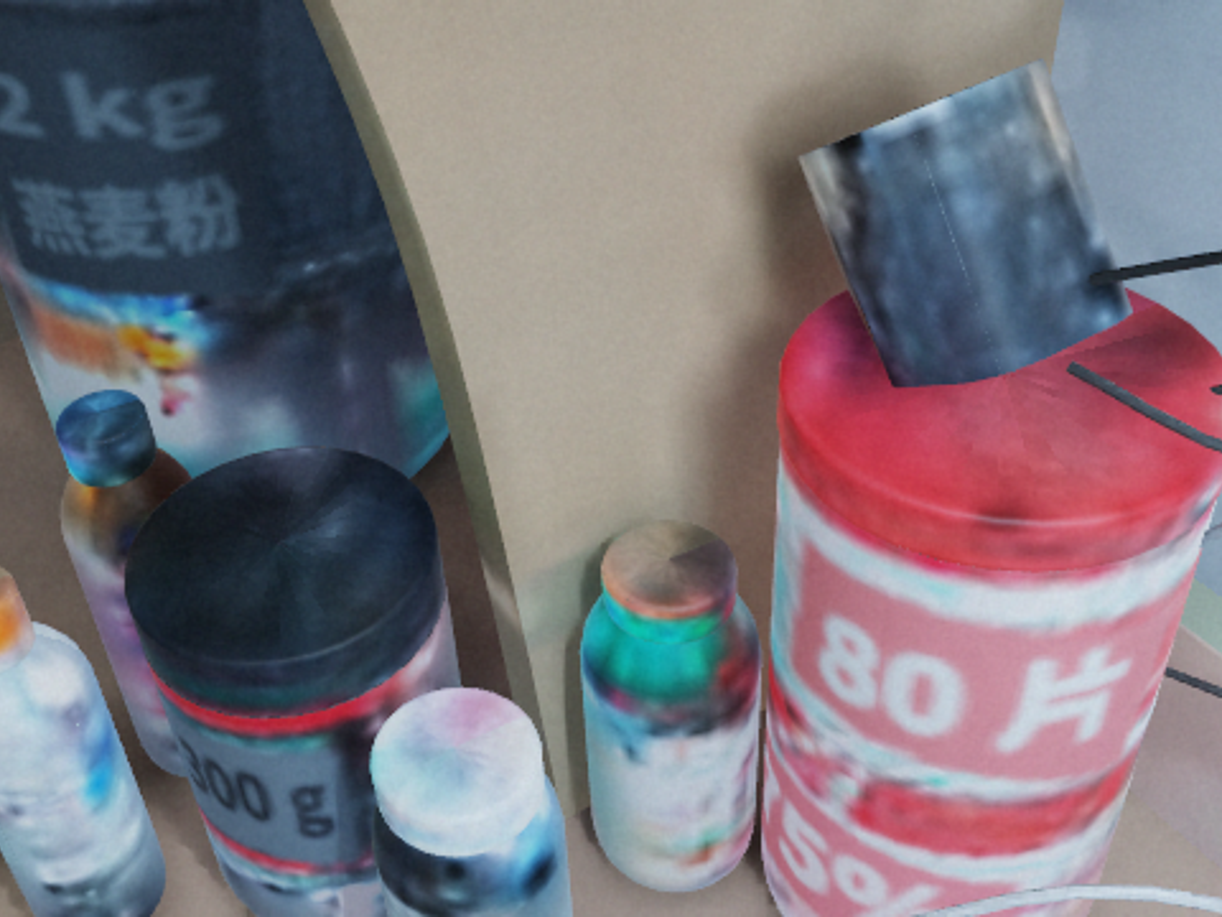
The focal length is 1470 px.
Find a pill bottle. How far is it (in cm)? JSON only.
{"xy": [472, 788], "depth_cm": 34.0}
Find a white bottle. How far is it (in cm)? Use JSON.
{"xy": [82, 852], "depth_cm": 41.4}
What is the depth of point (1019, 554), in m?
0.287
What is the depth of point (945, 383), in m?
0.300
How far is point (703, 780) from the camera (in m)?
0.396
